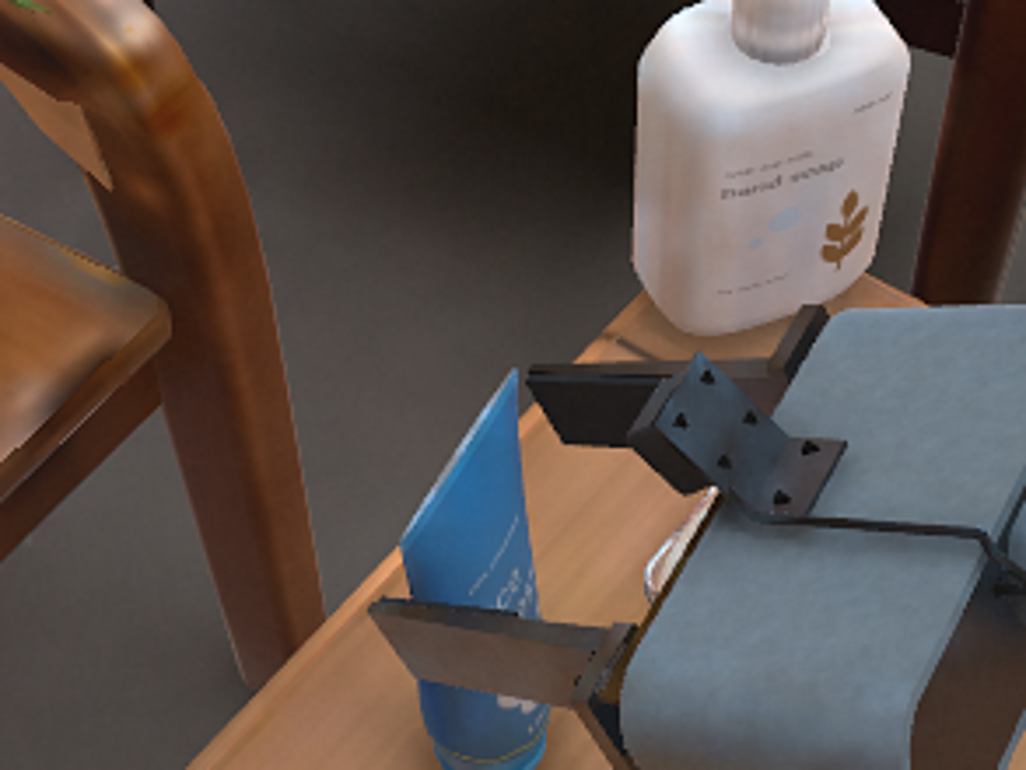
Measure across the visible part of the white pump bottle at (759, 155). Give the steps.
Real size ≈ 9.3 cm
Opposite edges: (637, 155), (892, 155)
Size in the image = 892 - 637 = 255 px
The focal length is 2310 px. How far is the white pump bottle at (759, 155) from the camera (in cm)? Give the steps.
Depth = focal length · real size / size in the image = 2310 · 9.3 / 255 = 84.2 cm
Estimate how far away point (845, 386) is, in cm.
61.8
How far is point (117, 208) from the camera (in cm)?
110.0
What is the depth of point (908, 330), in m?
0.623
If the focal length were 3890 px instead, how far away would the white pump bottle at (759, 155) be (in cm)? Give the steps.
Depth = focal length · real size / size in the image = 3890 · 9.3 / 255 = 141.9 cm
